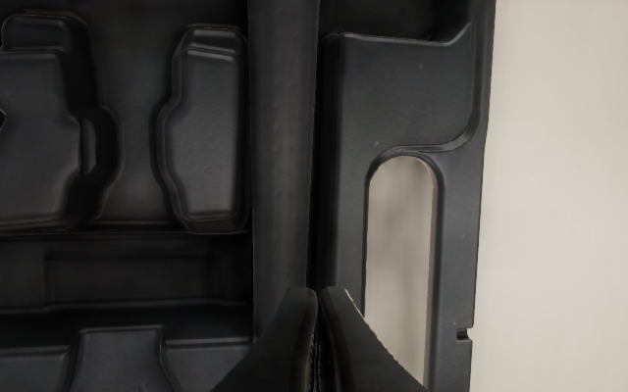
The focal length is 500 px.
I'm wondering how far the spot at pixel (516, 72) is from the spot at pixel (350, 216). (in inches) About 3.5 inches.
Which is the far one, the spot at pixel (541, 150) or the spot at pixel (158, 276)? The spot at pixel (541, 150).
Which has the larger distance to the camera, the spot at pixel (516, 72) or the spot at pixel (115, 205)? The spot at pixel (516, 72).
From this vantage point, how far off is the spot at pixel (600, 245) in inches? About 7.9 inches.
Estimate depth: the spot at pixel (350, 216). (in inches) About 6.0 inches.
